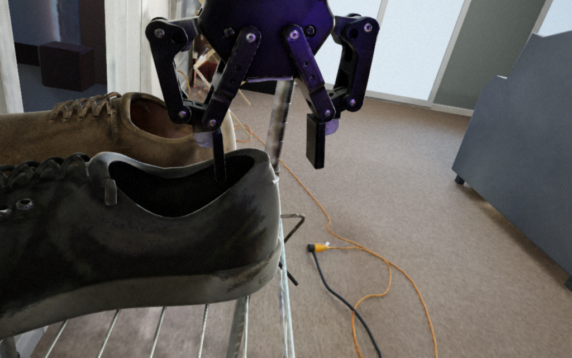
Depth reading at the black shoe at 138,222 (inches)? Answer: 9.4
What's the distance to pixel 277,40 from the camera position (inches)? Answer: 8.7
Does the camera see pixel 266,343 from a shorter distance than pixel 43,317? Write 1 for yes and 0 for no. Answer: 0
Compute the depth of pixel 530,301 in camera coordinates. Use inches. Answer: 51.0
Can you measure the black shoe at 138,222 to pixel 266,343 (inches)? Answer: 31.7
